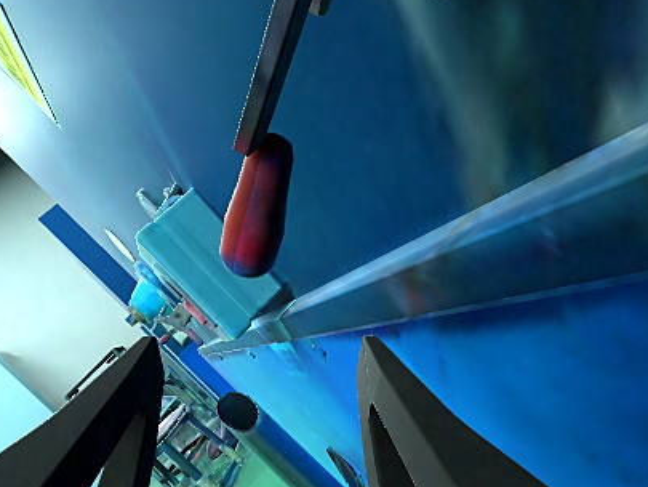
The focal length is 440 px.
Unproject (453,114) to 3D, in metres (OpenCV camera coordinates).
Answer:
(0.031, -0.031, 0.122)

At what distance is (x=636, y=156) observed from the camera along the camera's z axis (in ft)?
0.283

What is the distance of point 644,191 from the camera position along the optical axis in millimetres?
82

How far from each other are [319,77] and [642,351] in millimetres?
111

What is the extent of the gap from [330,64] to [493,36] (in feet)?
0.163

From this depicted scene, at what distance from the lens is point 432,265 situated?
13.5cm

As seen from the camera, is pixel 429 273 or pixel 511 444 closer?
pixel 429 273

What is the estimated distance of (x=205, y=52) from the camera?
17.6 centimetres

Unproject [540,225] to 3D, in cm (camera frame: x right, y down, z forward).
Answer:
(4.4, -0.2, 10.0)

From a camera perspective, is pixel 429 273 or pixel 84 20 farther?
pixel 84 20

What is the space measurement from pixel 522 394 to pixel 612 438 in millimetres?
25

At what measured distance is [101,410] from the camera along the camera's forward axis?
6.1 centimetres

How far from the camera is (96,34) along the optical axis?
9.03 inches

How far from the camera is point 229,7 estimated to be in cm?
15.0

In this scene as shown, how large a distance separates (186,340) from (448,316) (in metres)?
1.654

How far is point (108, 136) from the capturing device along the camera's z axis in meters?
0.346

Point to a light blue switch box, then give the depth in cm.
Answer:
(223, 305), 27.6 cm

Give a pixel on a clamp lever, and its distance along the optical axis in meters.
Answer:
(256, 245), 0.107 meters
